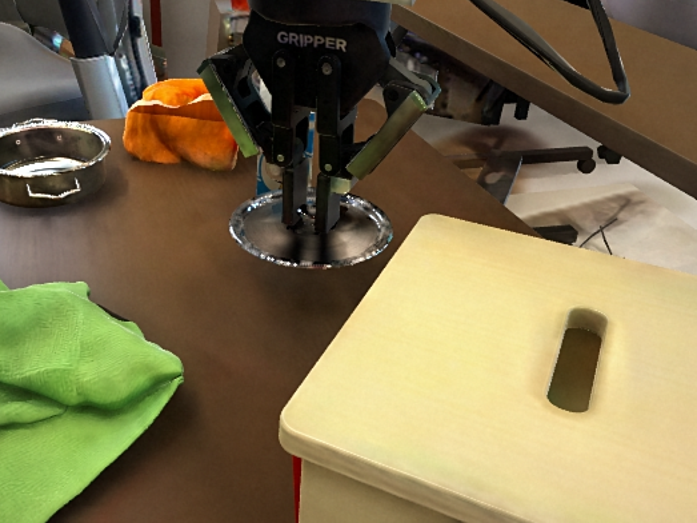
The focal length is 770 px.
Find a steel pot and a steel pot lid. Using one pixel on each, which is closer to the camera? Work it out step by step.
Steel pot: pixel (64, 148), depth: about 62.3 cm
Steel pot lid: pixel (263, 224), depth: about 46.0 cm
Depths: 46.0 < 62.3
Answer: steel pot lid
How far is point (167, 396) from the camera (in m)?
0.353
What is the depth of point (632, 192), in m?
2.165
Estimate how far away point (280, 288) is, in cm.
47.3
